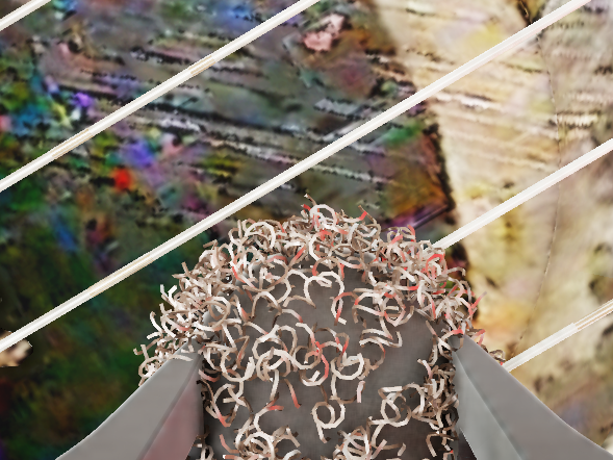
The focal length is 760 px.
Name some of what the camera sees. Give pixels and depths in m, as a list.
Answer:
- wire rack (535, 26): 0.129 m

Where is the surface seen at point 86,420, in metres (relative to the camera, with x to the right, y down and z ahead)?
(-0.086, 0.074, 0.298)

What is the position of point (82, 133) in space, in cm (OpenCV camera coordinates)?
(-3.8, -1.7, 13.1)

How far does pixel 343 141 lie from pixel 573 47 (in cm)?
17.9

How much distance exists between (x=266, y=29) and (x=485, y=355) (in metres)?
0.066

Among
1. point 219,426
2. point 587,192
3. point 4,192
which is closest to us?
point 219,426

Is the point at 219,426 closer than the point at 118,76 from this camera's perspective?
Yes

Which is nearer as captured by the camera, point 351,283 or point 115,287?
point 351,283

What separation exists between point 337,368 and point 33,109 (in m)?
0.231

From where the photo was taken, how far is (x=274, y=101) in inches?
11.57

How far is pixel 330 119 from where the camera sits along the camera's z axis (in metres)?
0.294

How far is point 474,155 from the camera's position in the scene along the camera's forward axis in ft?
0.953

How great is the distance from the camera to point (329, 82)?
0.295 meters

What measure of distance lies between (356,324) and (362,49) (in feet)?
0.677

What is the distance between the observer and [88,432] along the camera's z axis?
0.979 ft

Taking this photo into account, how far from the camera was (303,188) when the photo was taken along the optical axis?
292mm

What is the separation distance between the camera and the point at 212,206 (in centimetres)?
29.1

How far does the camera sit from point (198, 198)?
11.48 inches
